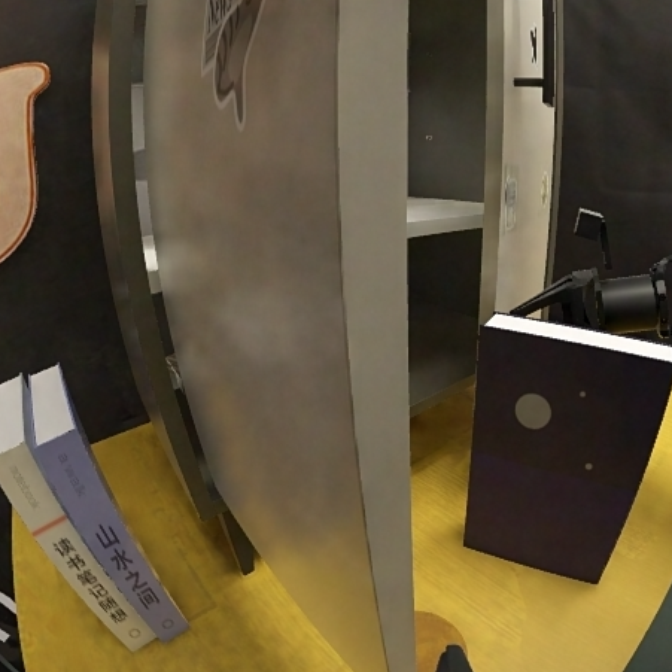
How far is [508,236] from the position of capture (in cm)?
38.0

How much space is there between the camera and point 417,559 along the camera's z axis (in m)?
0.421

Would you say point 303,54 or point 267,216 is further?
point 267,216

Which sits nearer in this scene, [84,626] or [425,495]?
[84,626]

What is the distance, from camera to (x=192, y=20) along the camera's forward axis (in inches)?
5.18

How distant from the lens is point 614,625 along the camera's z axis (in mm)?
284

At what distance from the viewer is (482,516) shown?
39.4 centimetres

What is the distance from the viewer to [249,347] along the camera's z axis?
0.141m

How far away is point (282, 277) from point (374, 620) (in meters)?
0.117

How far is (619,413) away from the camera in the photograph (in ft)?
0.897

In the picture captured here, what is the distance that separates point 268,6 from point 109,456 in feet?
2.415

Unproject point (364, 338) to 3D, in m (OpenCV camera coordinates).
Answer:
(0.006, 0.001, 0.086)

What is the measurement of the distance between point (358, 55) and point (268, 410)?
0.109 m

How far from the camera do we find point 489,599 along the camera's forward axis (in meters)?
0.354

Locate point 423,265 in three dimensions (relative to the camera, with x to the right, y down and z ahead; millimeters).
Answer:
(164, -134, 793)

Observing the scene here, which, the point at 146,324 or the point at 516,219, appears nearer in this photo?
the point at 146,324

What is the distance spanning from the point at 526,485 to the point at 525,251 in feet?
0.853

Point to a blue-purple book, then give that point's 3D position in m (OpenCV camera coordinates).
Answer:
(99, 532), at (-0.199, 0.149, 0.286)
